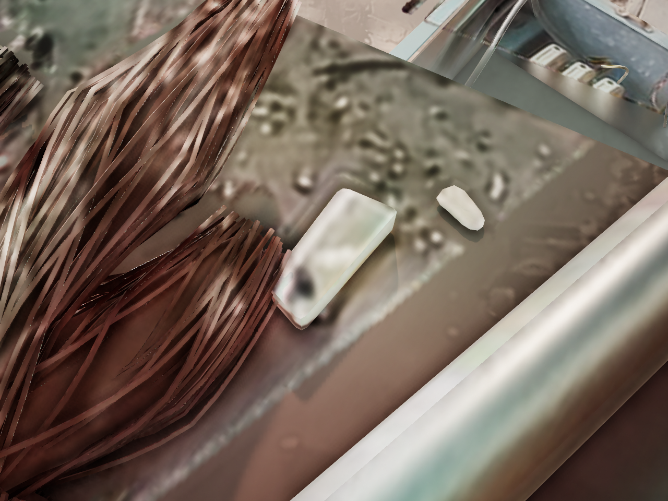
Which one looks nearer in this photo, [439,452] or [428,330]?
[439,452]

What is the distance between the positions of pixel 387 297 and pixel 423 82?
62 mm

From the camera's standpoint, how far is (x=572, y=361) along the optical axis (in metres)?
0.12

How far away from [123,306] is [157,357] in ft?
0.04

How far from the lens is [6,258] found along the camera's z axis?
0.11 metres

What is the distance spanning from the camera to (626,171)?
0.17 meters

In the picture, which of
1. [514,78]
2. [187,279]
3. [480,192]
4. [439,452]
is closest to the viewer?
[439,452]

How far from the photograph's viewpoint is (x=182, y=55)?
130mm

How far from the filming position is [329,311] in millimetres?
150

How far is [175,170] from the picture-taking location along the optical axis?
4.91 inches

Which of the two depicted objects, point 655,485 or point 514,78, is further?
point 514,78

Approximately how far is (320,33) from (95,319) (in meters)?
0.10

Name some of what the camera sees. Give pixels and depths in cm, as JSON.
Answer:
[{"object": "small off-white chip", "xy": [463, 212], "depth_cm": 15.8}, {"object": "off-white rectangular block", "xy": [346, 234], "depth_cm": 14.7}]

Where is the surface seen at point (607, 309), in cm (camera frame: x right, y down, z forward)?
(5.1, 1.1, 12.1)

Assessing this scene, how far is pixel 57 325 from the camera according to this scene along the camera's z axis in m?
0.12

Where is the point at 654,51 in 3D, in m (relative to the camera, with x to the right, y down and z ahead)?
(0.555, -0.345, 1.124)

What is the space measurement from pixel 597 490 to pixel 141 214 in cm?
10.9

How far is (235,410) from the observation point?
0.14 m
